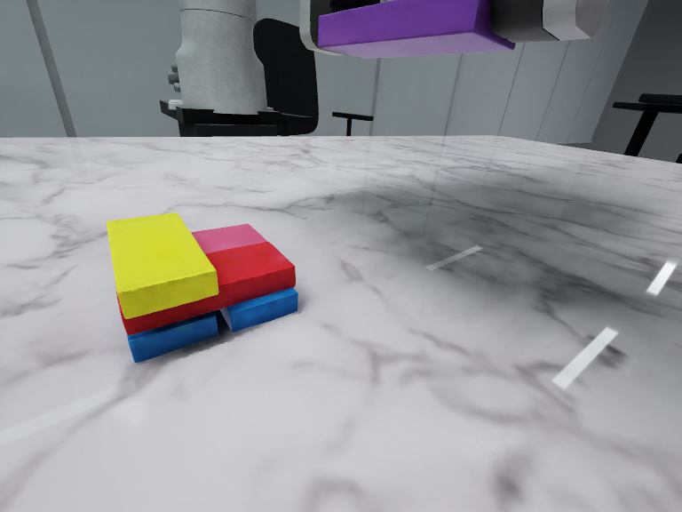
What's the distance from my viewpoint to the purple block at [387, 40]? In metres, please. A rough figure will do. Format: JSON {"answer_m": 0.07}
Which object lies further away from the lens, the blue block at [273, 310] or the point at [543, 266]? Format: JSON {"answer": "point at [543, 266]"}
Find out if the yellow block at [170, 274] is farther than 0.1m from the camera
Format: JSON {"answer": false}
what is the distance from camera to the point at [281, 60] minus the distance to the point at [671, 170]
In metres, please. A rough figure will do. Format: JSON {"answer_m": 1.27}
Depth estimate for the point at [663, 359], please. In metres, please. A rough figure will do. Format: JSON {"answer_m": 0.09}
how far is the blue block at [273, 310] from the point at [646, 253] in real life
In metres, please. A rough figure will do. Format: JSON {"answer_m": 0.18}
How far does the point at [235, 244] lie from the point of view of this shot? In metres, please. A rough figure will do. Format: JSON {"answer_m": 0.10}
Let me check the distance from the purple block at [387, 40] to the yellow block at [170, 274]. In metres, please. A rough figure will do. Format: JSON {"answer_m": 0.07}
